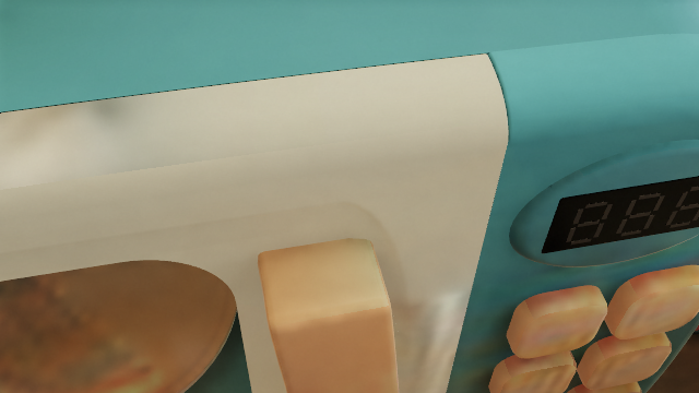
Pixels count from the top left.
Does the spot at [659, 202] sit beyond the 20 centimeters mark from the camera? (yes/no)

No

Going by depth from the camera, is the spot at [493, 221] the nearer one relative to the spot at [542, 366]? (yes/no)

Yes

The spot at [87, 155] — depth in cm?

It's 9.3 centimeters away.

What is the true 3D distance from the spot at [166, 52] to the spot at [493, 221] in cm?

Somewhere around 5.5 centimeters.

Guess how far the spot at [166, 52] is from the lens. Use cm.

That's 10.3 centimeters.

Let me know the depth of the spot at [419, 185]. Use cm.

Its depth is about 10.5 centimeters.

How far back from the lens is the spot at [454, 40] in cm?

10.6 centimeters.

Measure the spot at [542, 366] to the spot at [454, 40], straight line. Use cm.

Roughly 7.8 centimeters in a straight line.

